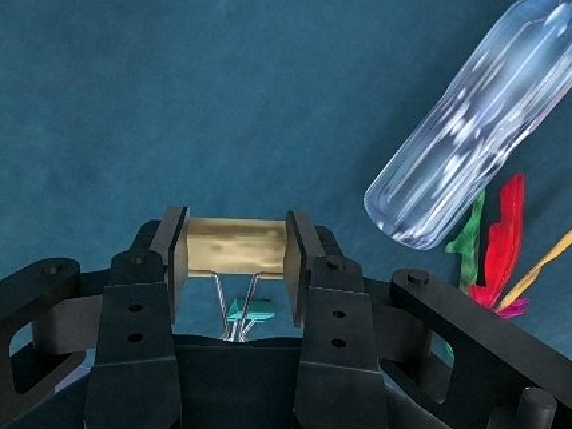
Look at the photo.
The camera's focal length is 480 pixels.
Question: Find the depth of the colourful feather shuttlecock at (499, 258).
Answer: 40.0 centimetres.

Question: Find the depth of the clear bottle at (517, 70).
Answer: 25.8 centimetres.

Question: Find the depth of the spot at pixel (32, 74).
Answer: 22.3 centimetres.

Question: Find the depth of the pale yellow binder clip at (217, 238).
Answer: 15.4 centimetres.

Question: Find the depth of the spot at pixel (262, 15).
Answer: 24.1 centimetres.

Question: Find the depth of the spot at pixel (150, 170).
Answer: 27.5 centimetres.

